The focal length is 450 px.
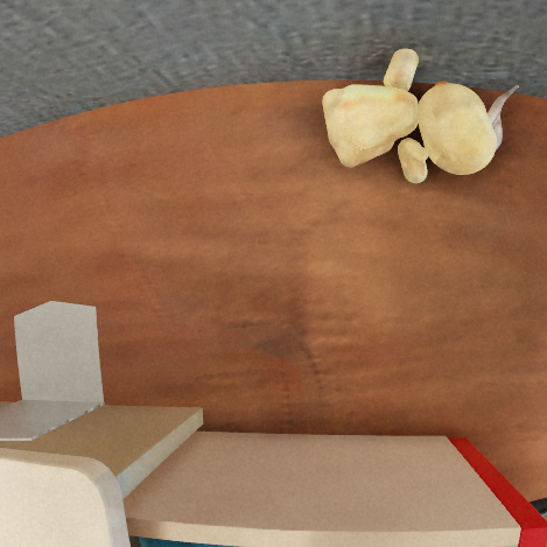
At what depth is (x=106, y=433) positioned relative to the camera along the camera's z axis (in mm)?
142

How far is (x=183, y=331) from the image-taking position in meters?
0.188

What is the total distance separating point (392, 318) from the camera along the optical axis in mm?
178

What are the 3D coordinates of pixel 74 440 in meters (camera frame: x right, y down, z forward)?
(-0.068, 0.051, 0.133)

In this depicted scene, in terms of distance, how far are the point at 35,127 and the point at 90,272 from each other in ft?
0.286

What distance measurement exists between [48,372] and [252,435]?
0.104 m

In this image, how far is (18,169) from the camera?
0.676 feet

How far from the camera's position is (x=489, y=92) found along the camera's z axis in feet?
0.591

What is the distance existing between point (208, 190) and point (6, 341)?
12.4cm

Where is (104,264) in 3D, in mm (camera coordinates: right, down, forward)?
(-76, -7, 195)

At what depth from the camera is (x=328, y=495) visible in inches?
4.50

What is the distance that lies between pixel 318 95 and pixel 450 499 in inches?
6.53

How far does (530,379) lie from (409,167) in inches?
4.05

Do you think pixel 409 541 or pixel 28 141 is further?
pixel 28 141

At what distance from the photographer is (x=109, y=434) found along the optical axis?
14.1 cm

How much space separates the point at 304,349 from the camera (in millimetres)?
181

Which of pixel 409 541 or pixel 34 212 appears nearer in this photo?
pixel 409 541

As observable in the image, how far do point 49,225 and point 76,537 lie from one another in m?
0.157

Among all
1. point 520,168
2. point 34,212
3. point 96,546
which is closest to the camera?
point 96,546

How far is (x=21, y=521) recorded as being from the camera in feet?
0.279

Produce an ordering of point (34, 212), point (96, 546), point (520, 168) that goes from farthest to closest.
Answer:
point (34, 212)
point (520, 168)
point (96, 546)

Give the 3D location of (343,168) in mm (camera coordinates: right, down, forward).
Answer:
(28, -44, 185)

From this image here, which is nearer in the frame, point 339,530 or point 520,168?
point 339,530
